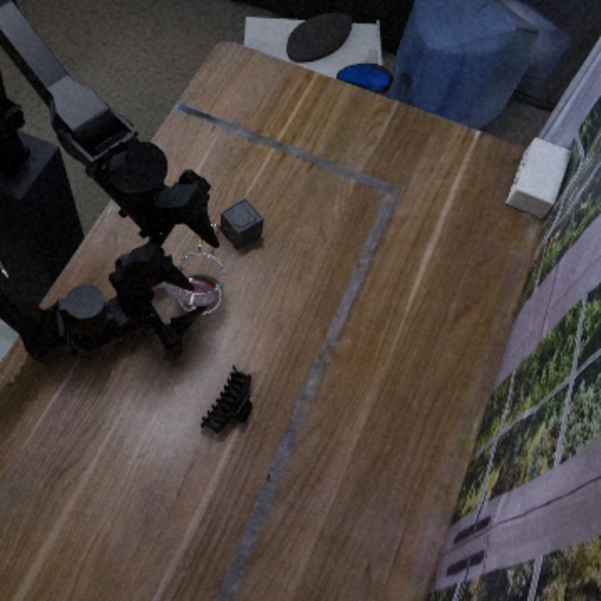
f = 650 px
Relative to the camera, the white box at column 526, row 196 sits at a depth of 1247 mm.
From the lens, the point at column 295, row 47 is about 2214 mm away.
Between the point at column 554, row 581 and the dark grey block at column 235, row 220, the one closer to the camera is the point at column 554, row 581.
Looking through the camera, the point at column 184, row 320 is about 1012 mm away.
Between the point at column 533, row 181 and the point at column 395, row 7, the greater distance from the camera belongs to the point at column 395, row 7.
From the viewpoint of this photo, the point at column 164, row 583 is 866 mm away.
The distance from the camera to the point at column 409, row 596 is 911 mm.
